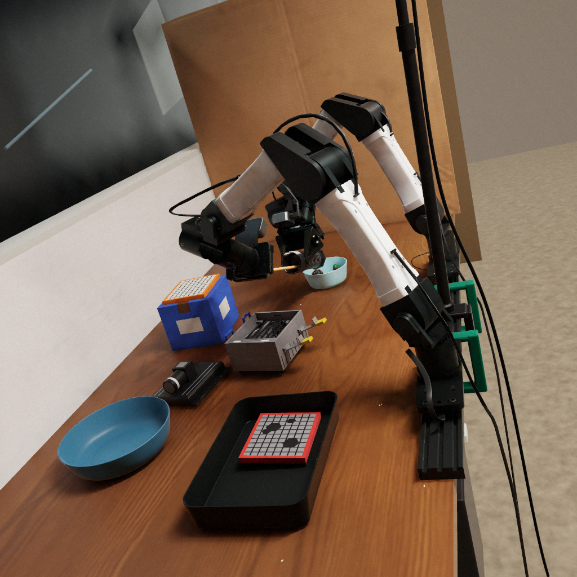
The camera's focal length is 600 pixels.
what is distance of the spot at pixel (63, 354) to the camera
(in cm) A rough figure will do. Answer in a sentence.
From the viewpoint of this photo, the spot at pixel (63, 354) is 127 cm away.

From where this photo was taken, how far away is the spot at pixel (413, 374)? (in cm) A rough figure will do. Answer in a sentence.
The depth of the spot at pixel (413, 374) is 106 cm.

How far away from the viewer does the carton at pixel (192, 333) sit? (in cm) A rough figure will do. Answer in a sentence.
Seen from the camera, the carton at pixel (192, 333) lies at a depth of 140 cm.

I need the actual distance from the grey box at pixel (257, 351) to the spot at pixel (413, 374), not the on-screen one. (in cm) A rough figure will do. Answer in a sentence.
The straight-line distance between the grey box at pixel (257, 351) and the spot at pixel (413, 374) is 31 cm.

